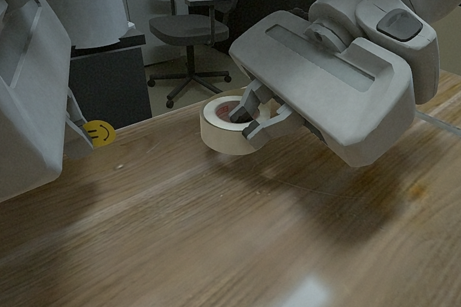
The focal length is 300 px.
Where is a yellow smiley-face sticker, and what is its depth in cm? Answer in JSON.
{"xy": [97, 131], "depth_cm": 24.1}
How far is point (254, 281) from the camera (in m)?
0.21
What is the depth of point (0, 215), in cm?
23.8
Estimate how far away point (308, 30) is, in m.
0.27
